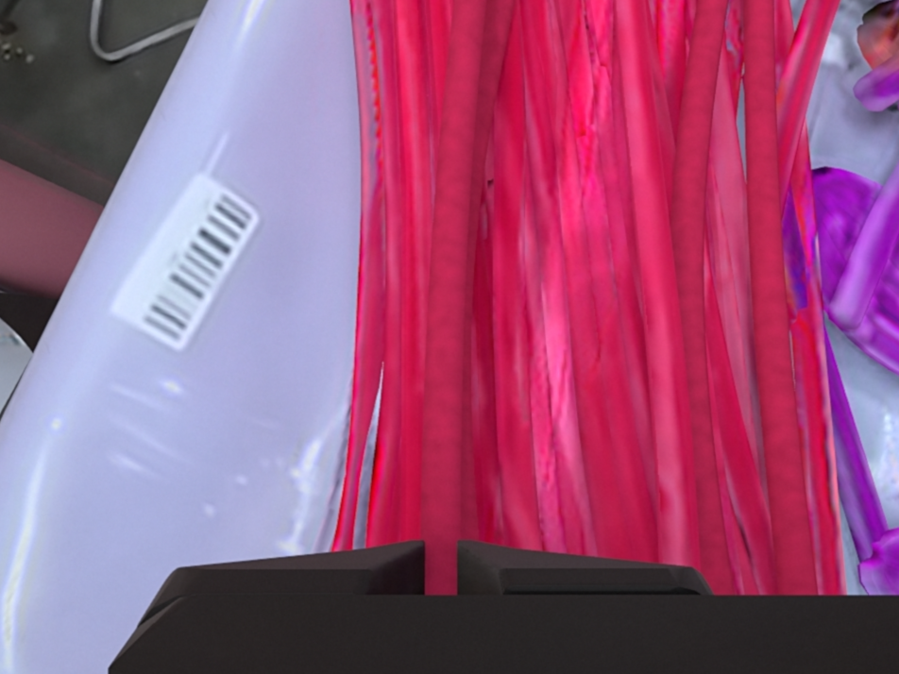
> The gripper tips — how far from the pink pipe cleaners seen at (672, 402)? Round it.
roughly 5 cm
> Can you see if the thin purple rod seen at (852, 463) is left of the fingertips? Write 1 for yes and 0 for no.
0
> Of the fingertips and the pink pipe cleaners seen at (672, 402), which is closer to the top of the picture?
the pink pipe cleaners seen at (672, 402)
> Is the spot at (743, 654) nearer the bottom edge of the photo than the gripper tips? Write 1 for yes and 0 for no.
1
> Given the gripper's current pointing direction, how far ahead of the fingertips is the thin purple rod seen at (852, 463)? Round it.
roughly 5 cm
